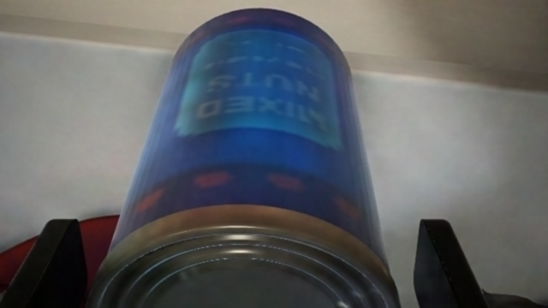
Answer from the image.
* **the blue cylindrical container located at [254, 97] depth:** 16 centimeters
* **greater camera distance (point [424, 51], point [163, 50]):** Point [424, 51]
* **point [185, 220] depth estimate:** 12 centimeters
* **point [163, 42] z distance from camera:** 22 centimeters
* **depth of point [159, 150]:** 15 centimeters
* **camera depth of point [86, 109]:** 23 centimeters
* **point [188, 143] camera distance:** 15 centimeters
